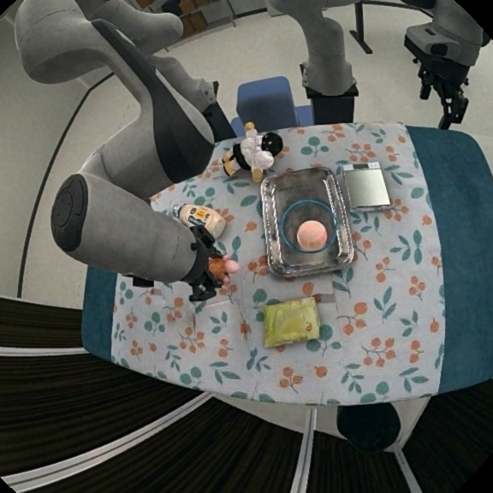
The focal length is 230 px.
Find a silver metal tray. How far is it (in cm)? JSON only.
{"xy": [273, 186], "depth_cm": 54.8}
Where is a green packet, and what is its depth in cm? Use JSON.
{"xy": [305, 327], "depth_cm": 42.7}
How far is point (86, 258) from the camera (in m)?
0.17
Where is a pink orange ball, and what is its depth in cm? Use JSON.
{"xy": [312, 235], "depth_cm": 42.7}
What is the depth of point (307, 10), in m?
0.30
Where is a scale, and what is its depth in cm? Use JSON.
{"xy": [369, 181], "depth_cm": 45.5}
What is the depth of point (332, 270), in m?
0.44
